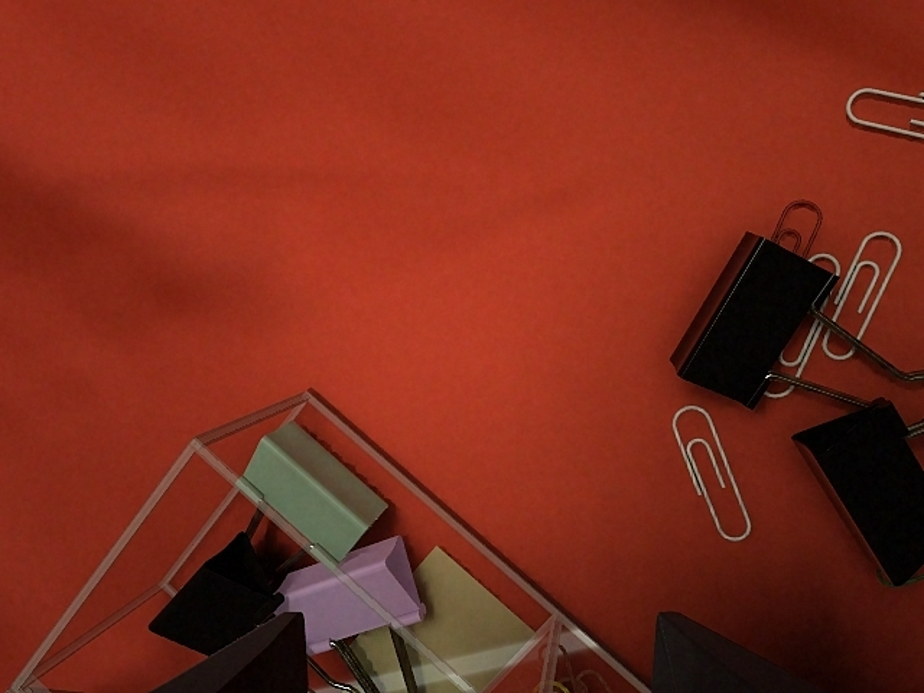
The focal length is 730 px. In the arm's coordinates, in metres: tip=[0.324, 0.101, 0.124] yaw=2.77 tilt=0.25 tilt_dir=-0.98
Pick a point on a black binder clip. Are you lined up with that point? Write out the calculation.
Black binder clip: at (875, 506)
Where the gripper would land: (533, 500)
Offset right in the picture: about 0.068 m
Offset up in the picture: about 0.008 m
Picture right, in the arm's axes = (cos(yaw), sin(yaw)) = (cos(2.77), sin(2.77)) = (-0.932, 0.363)
Picture up, in the arm's axes = (-sin(yaw), cos(yaw)) = (-0.363, -0.932)
Move = offset right * picture right + offset up * picture up = 0.068 * (-0.932, 0.363) + 0.008 * (-0.363, -0.932) = (-0.066, 0.017) m
Goal = tip + move = (0.324, 0.101) + (-0.066, 0.017) = (0.258, 0.118) m
Distance to move = sqrt((-0.066)^2 + 0.017^2) = 0.068 m
Lined up (within 0.02 m)? 0.068 >= 0.02, so no
